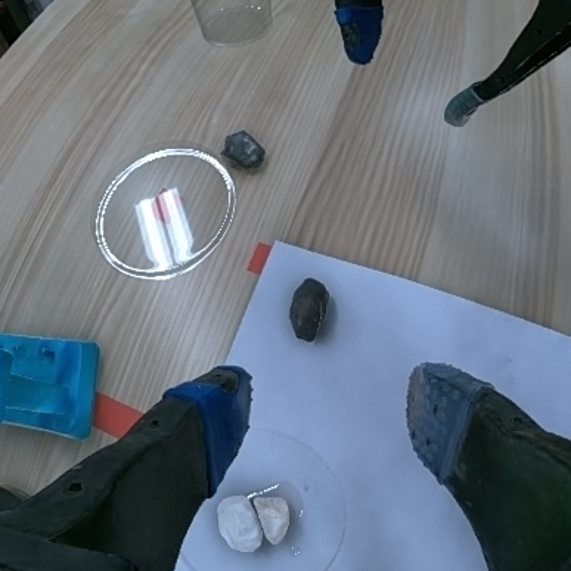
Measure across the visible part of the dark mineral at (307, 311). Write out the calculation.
Actual size ≈ 3.2 cm
Edges: (301, 339), (315, 280)
Size in pixels = √((315 - 301)² + (339 - 280)²) = 61 px
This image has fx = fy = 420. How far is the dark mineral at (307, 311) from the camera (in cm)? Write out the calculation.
Distance = focal length · actual size / size in pixels = 420 · 3.2 / 61 = 22.0 cm
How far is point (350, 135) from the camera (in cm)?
26.6
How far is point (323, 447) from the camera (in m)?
0.206
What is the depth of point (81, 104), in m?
0.297
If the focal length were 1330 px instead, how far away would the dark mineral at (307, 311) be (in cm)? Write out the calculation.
Distance = focal length · actual size / size in pixels = 1330 · 3.2 / 61 = 69.8 cm
